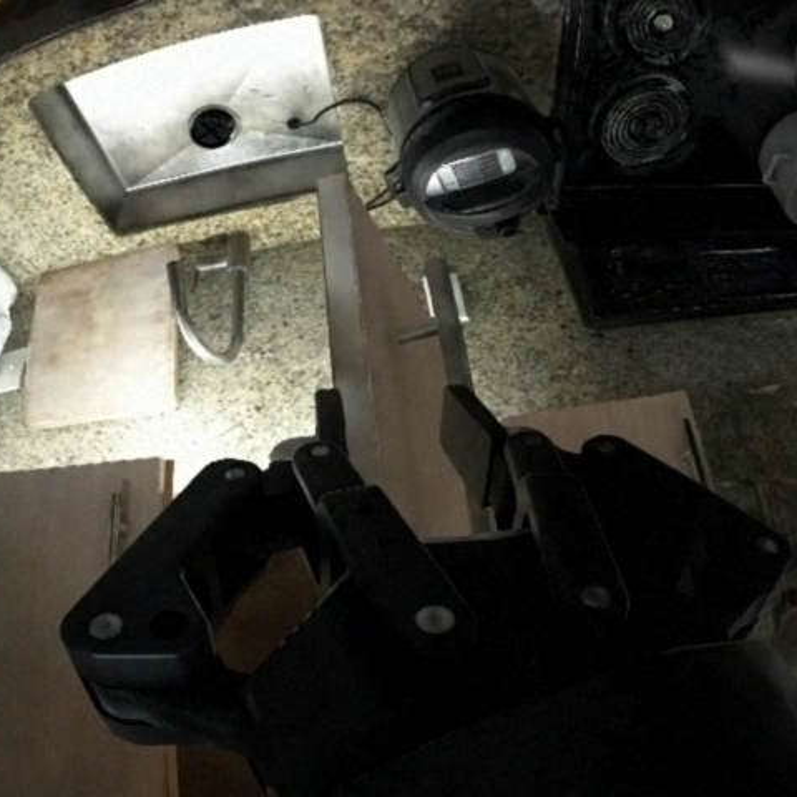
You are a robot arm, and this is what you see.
The forward offset of the surface at (341,362) from the gripper's fingertips along the gripper's axis is 64 mm.
For the fingers to line up with the surface at (415,312), the hand should shift 55 mm to the right.
Distance from the fingertips to the surface at (419,397): 135 mm.
